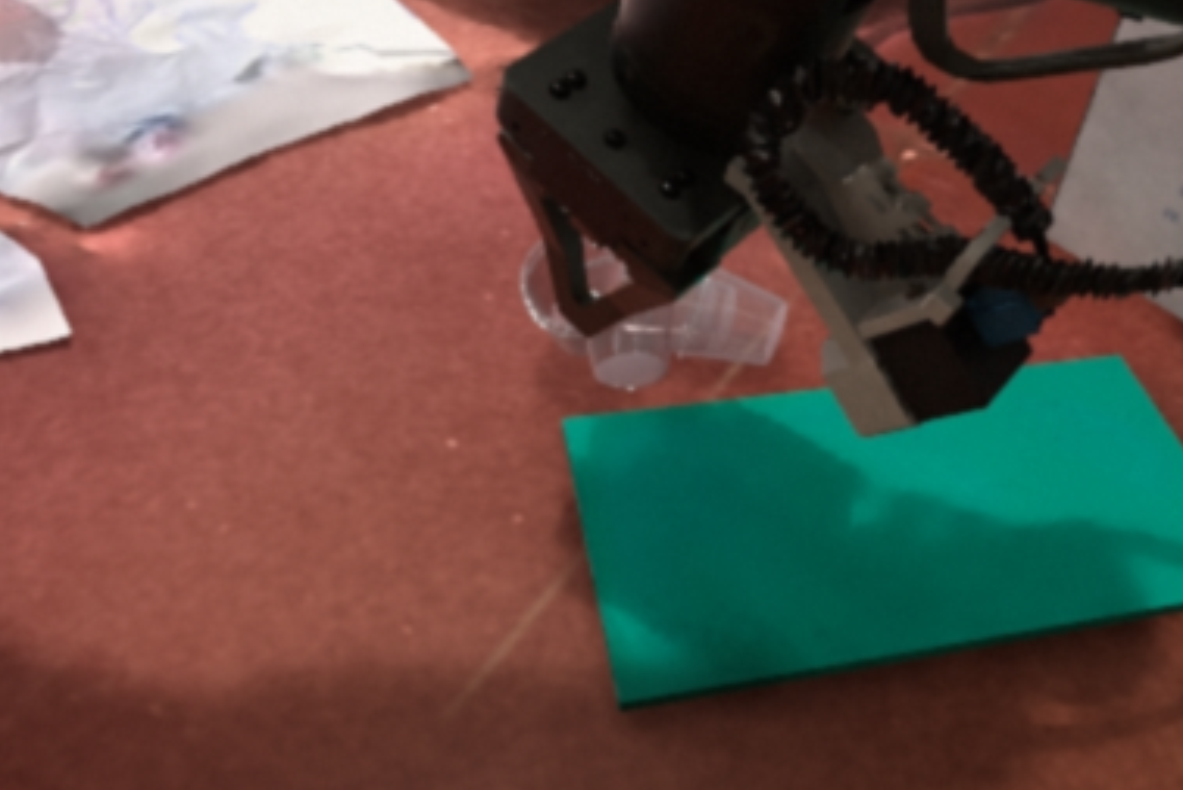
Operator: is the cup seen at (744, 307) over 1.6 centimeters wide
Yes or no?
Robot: yes
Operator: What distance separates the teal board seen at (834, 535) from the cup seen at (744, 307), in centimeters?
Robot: 10.3 centimeters
